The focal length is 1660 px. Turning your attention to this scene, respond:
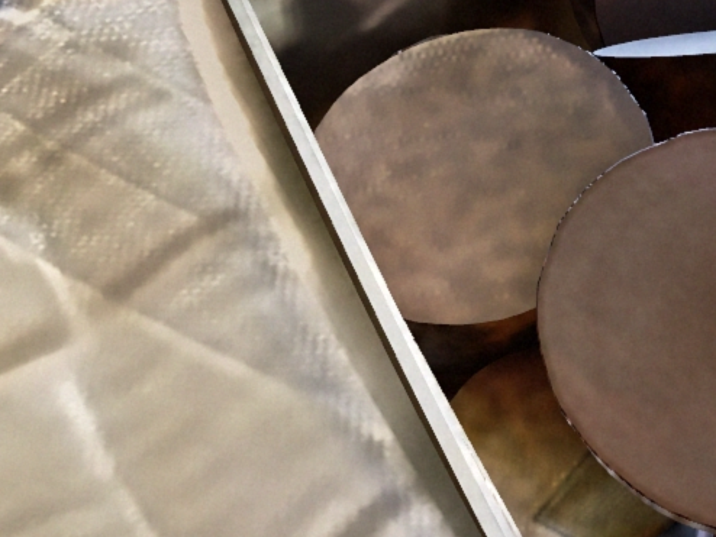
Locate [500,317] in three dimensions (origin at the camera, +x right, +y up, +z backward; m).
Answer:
(0.027, -0.009, -0.313)

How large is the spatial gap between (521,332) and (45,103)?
0.102 m

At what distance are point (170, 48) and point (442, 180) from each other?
0.060 metres

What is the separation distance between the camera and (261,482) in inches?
10.35

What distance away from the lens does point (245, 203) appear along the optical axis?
30.2 centimetres

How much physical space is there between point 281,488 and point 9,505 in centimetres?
4.4

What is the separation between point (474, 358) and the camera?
1.059ft

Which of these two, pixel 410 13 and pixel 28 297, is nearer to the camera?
pixel 28 297

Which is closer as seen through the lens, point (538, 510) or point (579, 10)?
point (538, 510)

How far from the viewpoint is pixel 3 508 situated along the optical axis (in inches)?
10.53

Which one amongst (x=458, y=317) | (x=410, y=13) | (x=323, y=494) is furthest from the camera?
(x=410, y=13)

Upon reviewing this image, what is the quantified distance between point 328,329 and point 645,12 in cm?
15.0

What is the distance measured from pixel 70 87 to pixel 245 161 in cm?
4.2

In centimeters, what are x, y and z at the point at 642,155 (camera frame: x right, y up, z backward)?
(4.9, 1.9, -28.3)

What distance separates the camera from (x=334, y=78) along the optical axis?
15.86 inches

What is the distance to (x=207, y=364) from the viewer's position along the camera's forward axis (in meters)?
0.280

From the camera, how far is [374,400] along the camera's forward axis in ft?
0.888

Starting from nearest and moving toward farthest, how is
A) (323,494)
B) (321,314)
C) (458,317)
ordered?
(323,494), (321,314), (458,317)

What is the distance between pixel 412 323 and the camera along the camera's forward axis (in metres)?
0.317

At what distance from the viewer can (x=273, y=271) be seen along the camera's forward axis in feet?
0.955

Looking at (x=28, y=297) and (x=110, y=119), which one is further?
(x=110, y=119)

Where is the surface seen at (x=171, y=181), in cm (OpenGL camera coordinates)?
(-3.4, 1.6, -30.7)

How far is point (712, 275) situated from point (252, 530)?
0.284ft
